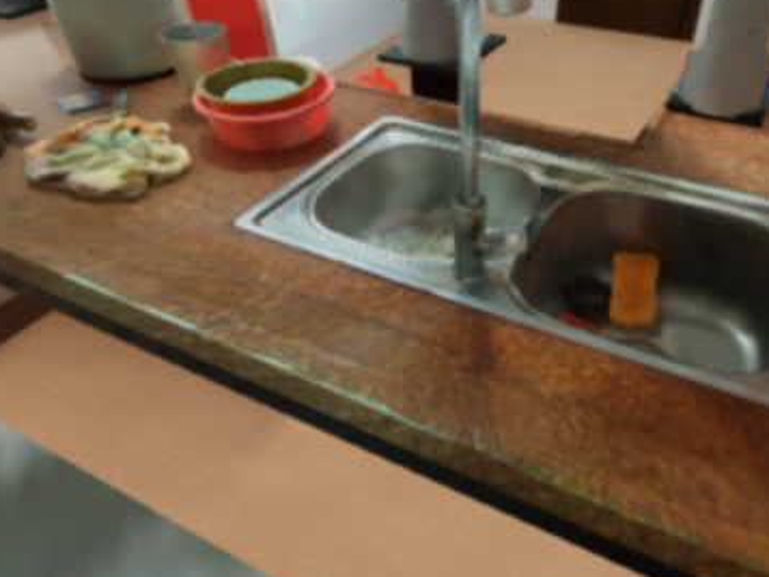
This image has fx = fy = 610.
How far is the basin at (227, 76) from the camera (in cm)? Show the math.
True size ≈ 18.7 cm
Edges: (196, 87), (310, 87)
Size in pixels = 310 − 196 = 114 px
Depth = focal length × true size ÷ size in pixels = 610 × 18.7 ÷ 114 = 100.1 cm
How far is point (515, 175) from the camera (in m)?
1.025
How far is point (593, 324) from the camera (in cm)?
100.5
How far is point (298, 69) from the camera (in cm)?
107.6
